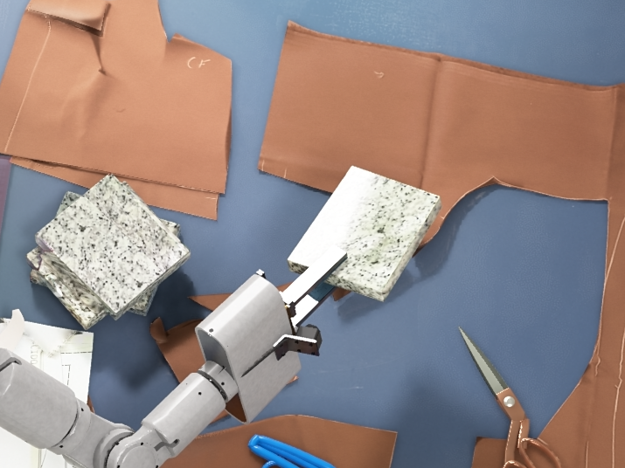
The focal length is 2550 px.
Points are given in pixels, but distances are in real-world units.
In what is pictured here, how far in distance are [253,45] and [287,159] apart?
162 mm

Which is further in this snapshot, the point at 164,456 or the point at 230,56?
the point at 230,56

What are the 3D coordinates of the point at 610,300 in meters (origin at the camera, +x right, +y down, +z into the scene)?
(0.343, 0.077, 2.947)

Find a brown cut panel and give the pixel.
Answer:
[163,99]

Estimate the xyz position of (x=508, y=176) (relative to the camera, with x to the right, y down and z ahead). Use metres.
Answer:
(0.231, -0.068, 3.017)

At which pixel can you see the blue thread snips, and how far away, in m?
(303, 460), 2.845 m

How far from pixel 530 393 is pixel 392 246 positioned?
0.891 feet

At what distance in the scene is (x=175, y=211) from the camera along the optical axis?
2.991m

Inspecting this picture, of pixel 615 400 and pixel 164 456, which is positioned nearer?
pixel 164 456

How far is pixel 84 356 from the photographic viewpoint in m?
2.903

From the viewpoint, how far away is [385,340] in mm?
2923

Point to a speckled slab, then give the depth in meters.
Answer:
(107, 246), 2.898 meters

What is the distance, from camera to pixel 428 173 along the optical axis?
3015mm

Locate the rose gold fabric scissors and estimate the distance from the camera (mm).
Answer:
(515, 413), 2875 mm

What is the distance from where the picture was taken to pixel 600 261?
297.3cm

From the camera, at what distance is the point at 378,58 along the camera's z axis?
3.086m

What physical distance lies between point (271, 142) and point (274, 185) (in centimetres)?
5.6

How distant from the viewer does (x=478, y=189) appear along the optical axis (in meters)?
3.012

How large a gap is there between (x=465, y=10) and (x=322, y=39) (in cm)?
18.1

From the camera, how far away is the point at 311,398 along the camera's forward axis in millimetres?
2889
